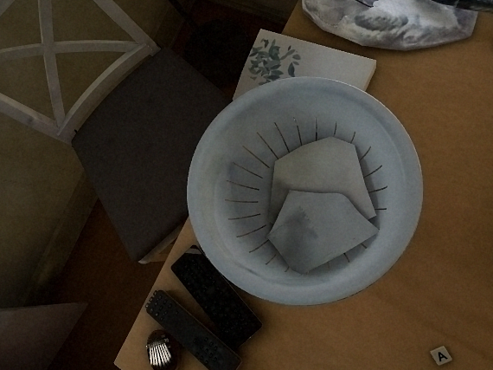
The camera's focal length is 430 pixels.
### Is the large black remote located at (x=232, y=327) more than 0.03 m wide, edge to edge?
yes

### Compute the real length of the large black remote located at (x=232, y=327). I need it in meters. A rough figure will do.
0.16 m

### Using depth, how far is the white colander bowl located at (x=264, y=282) from the small black remote located at (x=207, y=341)? I need it in meters. A rough figure will do.
0.20 m

### In the actual world, the small dark gadget located at (x=166, y=352) is how far from the large black remote located at (x=232, y=327)? I need it in meters. A rough figure will do.
0.12 m

### Judging by the image, how wide do you think the grey sheet located at (x=319, y=183) is? I need it in meters. A rough figure will do.
0.14 m

